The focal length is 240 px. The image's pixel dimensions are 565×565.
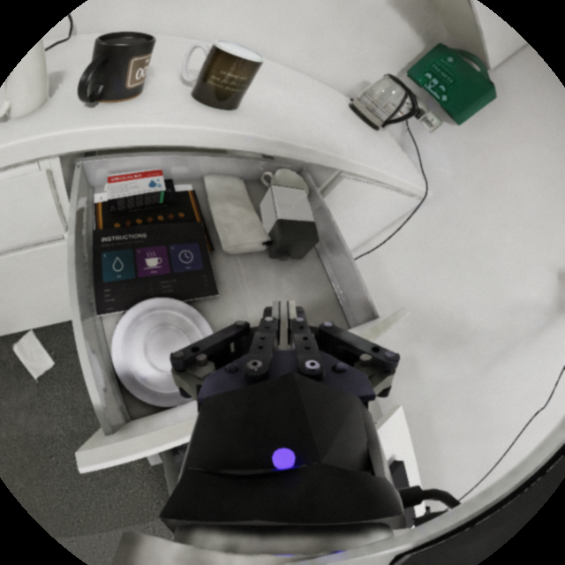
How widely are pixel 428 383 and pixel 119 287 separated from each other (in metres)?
1.319

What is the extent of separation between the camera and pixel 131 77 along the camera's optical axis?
0.179 m

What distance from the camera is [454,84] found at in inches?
20.61

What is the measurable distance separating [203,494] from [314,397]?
0.040 meters

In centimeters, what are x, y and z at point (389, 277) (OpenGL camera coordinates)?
(53.8, 2.4, -110.5)

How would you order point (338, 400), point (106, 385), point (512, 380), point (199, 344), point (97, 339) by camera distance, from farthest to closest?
point (512, 380) → point (97, 339) → point (106, 385) → point (199, 344) → point (338, 400)

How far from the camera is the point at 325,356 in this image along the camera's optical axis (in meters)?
0.116

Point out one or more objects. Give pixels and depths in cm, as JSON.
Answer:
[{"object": "dark brown mug", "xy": [216, 86], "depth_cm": 25.3}, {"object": "black manual", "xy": [140, 273], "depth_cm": 33.1}, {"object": "leaflet", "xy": [182, 214], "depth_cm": 41.5}]

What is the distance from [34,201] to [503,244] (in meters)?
1.315

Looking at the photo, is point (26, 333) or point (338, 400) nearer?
point (338, 400)

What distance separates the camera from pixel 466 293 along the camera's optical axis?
79.9 cm

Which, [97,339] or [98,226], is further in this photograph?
[98,226]

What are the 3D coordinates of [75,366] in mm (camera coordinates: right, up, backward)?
(-849, -346, -663)

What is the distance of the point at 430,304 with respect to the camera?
0.948 meters

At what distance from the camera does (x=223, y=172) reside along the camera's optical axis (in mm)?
487

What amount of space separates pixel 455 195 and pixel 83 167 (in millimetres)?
1189

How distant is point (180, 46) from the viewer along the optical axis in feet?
1.161

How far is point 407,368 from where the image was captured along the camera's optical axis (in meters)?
1.083
